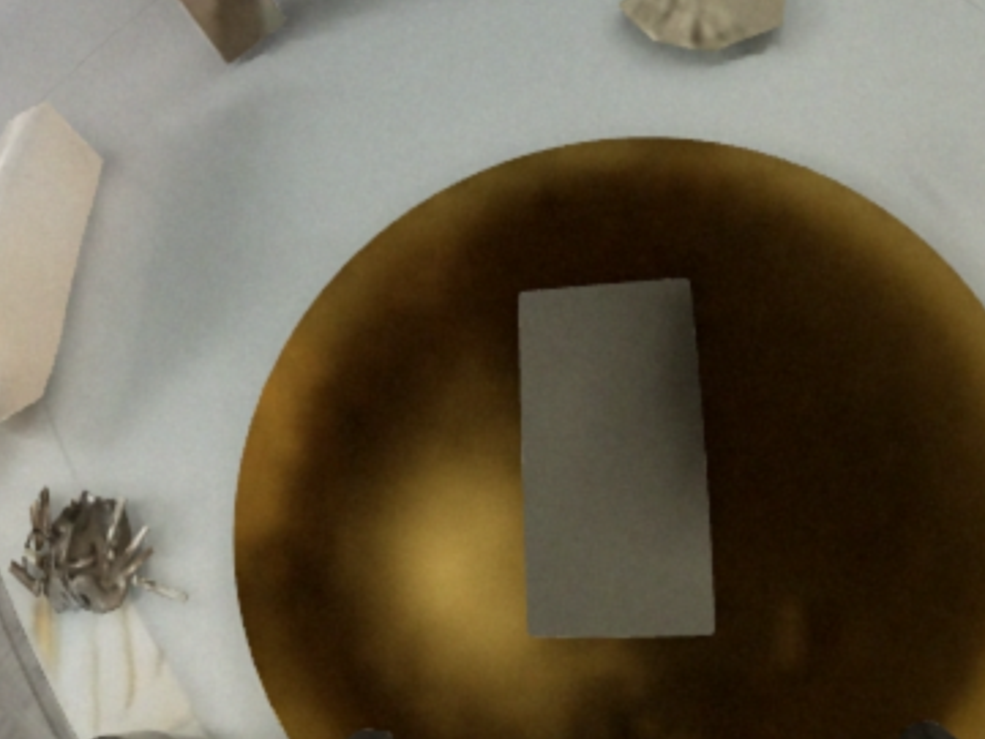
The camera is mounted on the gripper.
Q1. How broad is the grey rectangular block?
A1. 5.3 cm

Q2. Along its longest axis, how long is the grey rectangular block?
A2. 10.5 cm

